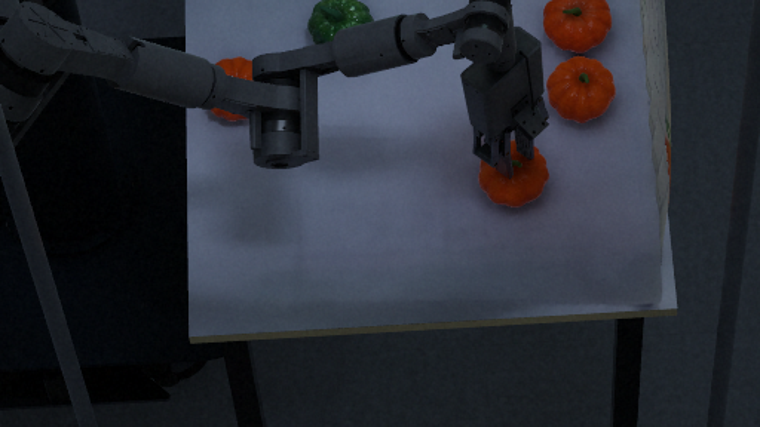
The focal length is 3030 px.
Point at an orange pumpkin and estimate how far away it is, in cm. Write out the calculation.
Position in the image: (585, 86)
Edges: (556, 65), (604, 112)
Size in the image = sqrt((604 - 556)^2 + (112 - 65)^2) = 67 px
Physical size ≈ 8.4 cm
Distance = focal length * physical size / size in the image = 3030 * 8.4 / 67 = 379.9 cm
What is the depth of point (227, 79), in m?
3.44
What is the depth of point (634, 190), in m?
3.71
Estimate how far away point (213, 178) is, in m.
3.74
